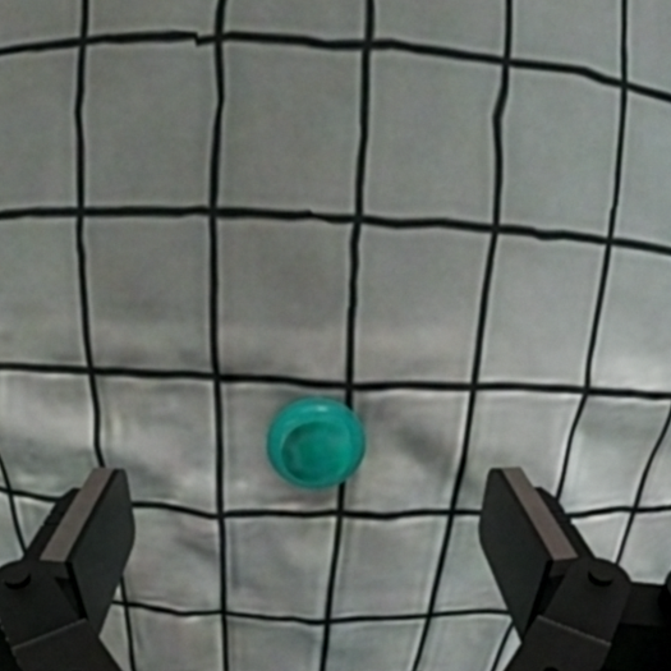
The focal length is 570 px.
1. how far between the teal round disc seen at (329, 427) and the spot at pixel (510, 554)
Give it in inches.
Around 2.5 in.
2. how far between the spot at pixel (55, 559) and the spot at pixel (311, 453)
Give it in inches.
Around 3.3 in.
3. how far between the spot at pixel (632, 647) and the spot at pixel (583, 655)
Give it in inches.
Around 1.1 in.
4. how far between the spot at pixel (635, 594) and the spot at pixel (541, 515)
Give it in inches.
Around 1.0 in.
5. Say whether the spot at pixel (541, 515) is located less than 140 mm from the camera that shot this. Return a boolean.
True
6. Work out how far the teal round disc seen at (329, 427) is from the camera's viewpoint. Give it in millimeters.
Around 159 mm.
